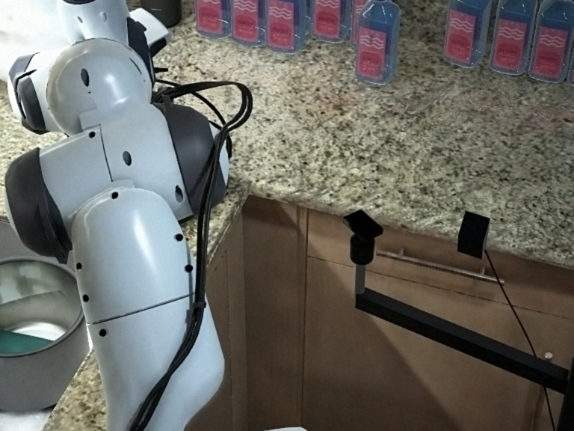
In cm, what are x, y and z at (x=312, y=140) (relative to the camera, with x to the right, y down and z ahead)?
(4.0, -12.1, 204.8)

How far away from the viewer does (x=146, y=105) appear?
124.1cm

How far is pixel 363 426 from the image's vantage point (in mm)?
2315

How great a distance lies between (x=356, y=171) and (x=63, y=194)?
34.50 inches

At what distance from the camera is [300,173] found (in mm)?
1988

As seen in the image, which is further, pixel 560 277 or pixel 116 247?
pixel 560 277

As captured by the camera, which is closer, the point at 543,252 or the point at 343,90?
the point at 543,252

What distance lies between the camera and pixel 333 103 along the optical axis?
6.953 ft

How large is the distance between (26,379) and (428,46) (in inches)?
36.84

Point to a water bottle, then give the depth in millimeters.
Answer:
(378, 28), 2075 millimeters

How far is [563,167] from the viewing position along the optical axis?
2003 millimetres

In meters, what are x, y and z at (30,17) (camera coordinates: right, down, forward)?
(-0.411, -0.316, 2.033)

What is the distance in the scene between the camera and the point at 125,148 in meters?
1.189

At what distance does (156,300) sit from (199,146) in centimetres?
16.9

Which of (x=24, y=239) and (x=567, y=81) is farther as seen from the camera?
(x=567, y=81)

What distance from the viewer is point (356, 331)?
2.154 metres

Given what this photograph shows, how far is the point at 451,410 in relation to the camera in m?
2.205

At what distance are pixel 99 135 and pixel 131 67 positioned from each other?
0.095 meters
